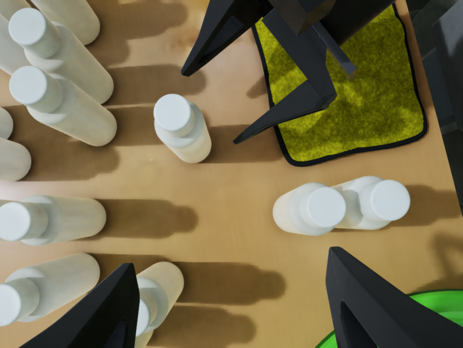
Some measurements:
end effector approach distance the white bottle at pixel x=67, y=100: 18.6 cm
pixel x=270, y=57 distance (gripper tips): 30.7 cm
distance, fingertips to pixel x=336, y=152: 28.3 cm
sideways alignment to the white bottle at pixel x=67, y=100: 11.3 cm left
planar end effector move to pixel x=273, y=329: 4.2 cm right / 22.8 cm down
pixel x=273, y=329 forward offset from the gripper tips along the tool axis: 16.1 cm
